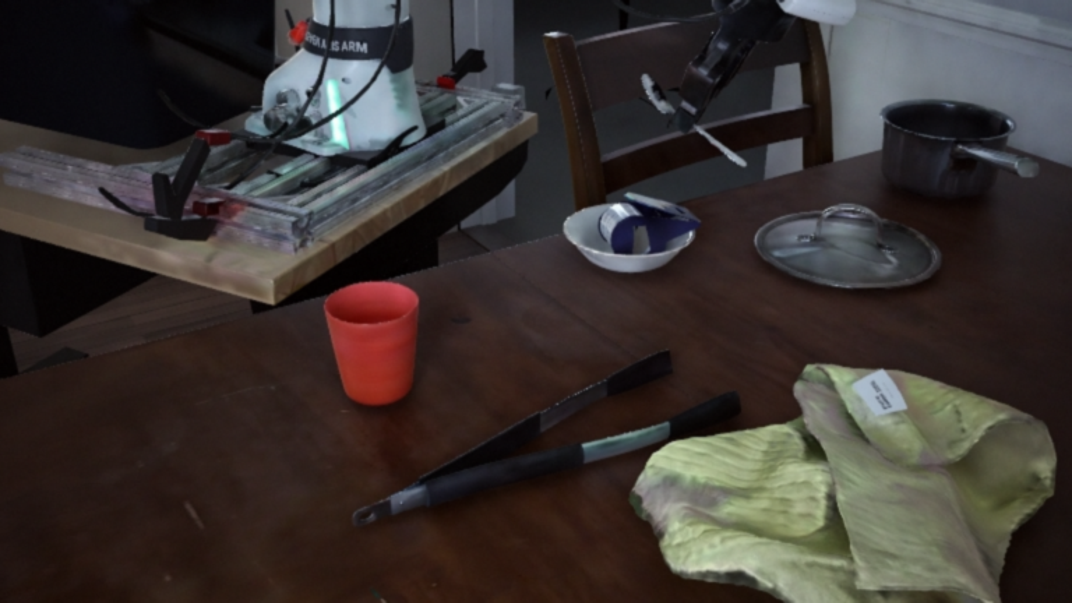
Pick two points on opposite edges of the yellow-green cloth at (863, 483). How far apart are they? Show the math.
Physical span ~ 30.1 cm
Edge pixels: (635, 483), (1054, 483)
Span in pixels = 1054 - 635 = 419 px
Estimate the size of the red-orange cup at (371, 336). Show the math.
Physical span ~ 10.4 cm
Edge pixels: (371, 281), (371, 404)
Span in pixels = 404 - 281 = 123 px
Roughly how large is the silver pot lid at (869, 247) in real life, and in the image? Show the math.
Physical span ~ 19.1 cm
Edge pixels: (755, 239), (940, 253)
Span in pixels = sqrt((940 - 755)**2 + (253 - 239)**2) = 186 px
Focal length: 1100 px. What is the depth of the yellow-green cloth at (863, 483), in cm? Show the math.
Depth = focal length * physical span / span in pixels = 1100 * 30.1 / 419 = 79.0 cm
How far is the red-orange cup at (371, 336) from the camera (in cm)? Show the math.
Depth = focal length * physical span / span in pixels = 1100 * 10.4 / 123 = 93.0 cm
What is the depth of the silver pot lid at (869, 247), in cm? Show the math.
Depth = focal length * physical span / span in pixels = 1100 * 19.1 / 186 = 113.0 cm
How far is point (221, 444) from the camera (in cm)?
86.6
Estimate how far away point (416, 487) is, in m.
0.78
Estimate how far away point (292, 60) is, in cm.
130.8
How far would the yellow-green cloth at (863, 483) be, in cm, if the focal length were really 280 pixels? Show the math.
Depth = focal length * physical span / span in pixels = 280 * 30.1 / 419 = 20.1 cm
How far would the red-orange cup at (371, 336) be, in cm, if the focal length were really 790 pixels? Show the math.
Depth = focal length * physical span / span in pixels = 790 * 10.4 / 123 = 66.8 cm
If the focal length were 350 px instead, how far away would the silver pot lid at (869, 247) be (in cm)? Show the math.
Depth = focal length * physical span / span in pixels = 350 * 19.1 / 186 = 35.9 cm
